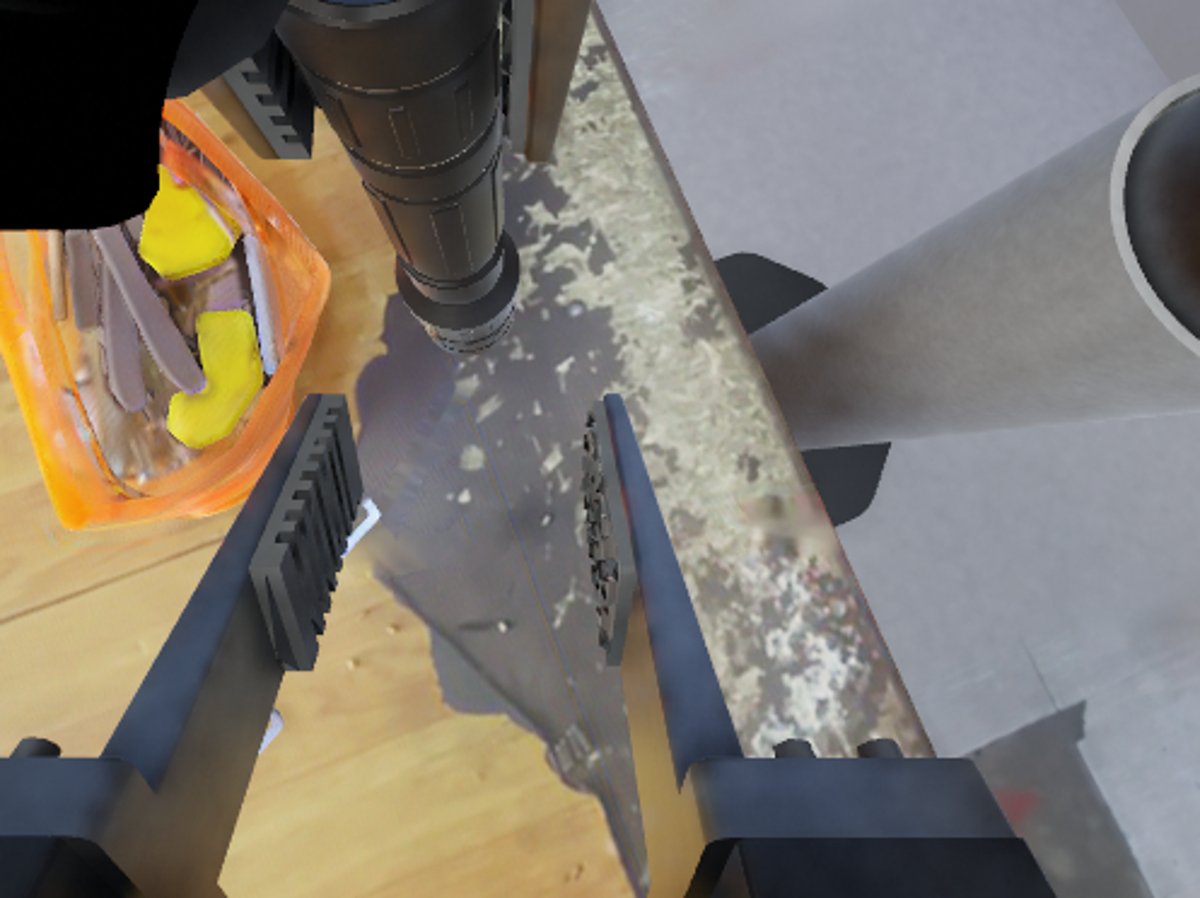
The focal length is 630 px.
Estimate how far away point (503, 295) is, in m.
0.160
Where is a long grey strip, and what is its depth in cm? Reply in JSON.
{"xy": [160, 324], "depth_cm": 26.3}
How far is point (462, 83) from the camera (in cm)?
7.2
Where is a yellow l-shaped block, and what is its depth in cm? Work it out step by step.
Location: (201, 418)
Endpoints: (199, 448), (241, 311)
Apparent size = √((241 - 199)² + (448 - 311)²) = 143 px
Physical size ≈ 5.9 cm
Depth = focal length · physical size / apparent size = 630 · 5.9 / 143 = 26.0 cm
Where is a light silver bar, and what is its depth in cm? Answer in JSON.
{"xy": [257, 276], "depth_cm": 27.0}
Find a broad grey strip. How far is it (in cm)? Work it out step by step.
Location: (121, 358)
Endpoints: (107, 266), (132, 412)
Apparent size = √((132 - 107)² + (412 - 266)²) = 148 px
Physical size ≈ 6.6 cm
Depth = focal length · physical size / apparent size = 630 · 6.6 / 148 = 28.1 cm
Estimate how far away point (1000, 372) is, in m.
0.417
